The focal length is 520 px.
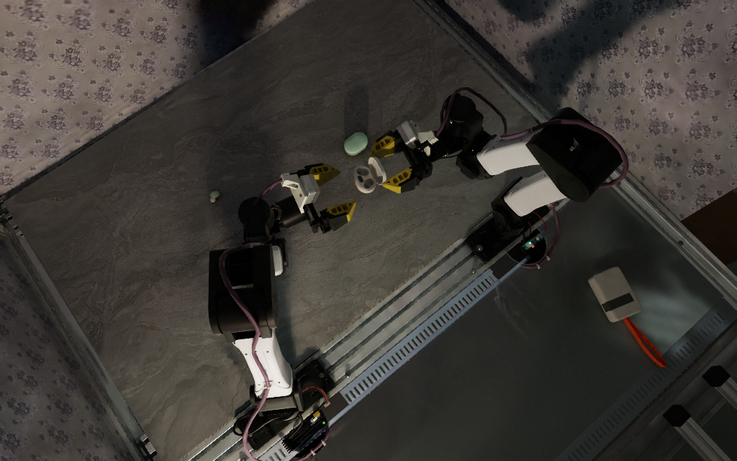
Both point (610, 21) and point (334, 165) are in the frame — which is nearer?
point (610, 21)

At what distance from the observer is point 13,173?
116.9 centimetres

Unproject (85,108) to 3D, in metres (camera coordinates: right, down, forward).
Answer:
(-0.636, -0.274, 1.160)

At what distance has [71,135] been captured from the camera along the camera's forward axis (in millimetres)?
1194

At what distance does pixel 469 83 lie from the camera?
128.5 cm

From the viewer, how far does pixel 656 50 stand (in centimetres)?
95.8

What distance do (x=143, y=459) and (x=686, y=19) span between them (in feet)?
4.306

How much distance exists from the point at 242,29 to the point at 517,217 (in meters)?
0.818

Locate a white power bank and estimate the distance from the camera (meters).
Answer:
[610,289], 1.084 meters

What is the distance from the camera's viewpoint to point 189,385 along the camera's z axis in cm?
105.4

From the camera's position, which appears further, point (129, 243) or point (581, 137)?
point (129, 243)

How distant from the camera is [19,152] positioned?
1135 mm

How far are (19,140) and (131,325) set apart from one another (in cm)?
46.8

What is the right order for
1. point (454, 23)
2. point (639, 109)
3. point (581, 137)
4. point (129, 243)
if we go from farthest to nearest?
point (454, 23) → point (129, 243) → point (639, 109) → point (581, 137)

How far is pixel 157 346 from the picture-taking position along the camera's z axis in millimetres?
1080

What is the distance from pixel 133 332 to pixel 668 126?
46.46 inches

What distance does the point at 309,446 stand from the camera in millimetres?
1057

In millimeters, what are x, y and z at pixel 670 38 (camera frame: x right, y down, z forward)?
(538, -342, 920)

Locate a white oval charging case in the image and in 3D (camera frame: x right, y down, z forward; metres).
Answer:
(369, 177), at (0.002, -0.106, 1.035)
